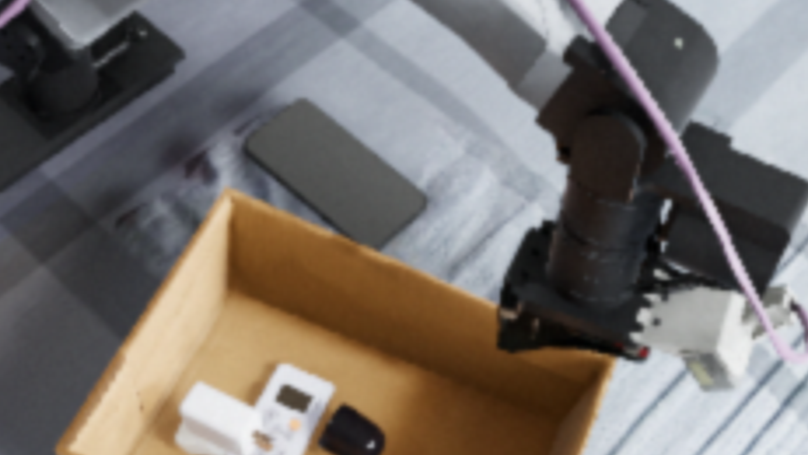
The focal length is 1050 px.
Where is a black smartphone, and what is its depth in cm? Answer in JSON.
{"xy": [288, 138], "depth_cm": 89.7}
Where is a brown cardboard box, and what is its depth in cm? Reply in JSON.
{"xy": [438, 383], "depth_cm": 81.0}
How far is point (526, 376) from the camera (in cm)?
76.9
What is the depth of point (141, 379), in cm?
73.1
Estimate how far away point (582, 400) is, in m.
0.756
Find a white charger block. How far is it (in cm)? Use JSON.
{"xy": [204, 418], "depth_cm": 69.9}
